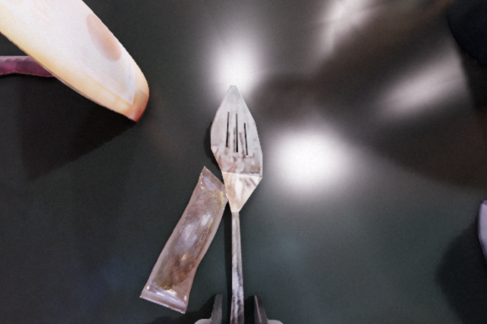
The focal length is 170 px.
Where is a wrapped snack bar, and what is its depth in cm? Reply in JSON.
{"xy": [181, 266], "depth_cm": 15.3}
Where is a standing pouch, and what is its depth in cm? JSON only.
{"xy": [61, 45], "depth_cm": 11.2}
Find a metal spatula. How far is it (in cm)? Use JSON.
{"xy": [235, 172], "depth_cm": 18.9}
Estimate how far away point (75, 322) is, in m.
0.158
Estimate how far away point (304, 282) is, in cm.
16.6
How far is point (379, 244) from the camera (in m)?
0.174
